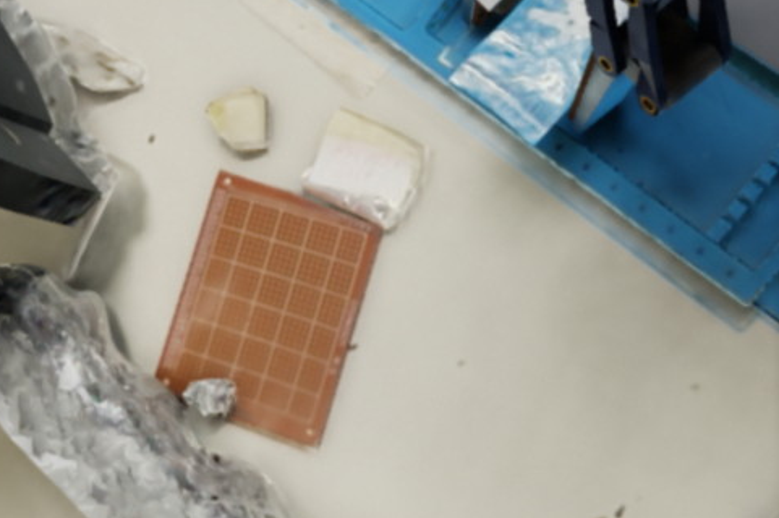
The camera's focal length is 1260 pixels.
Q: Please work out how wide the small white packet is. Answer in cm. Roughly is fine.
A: The small white packet: about 4 cm.
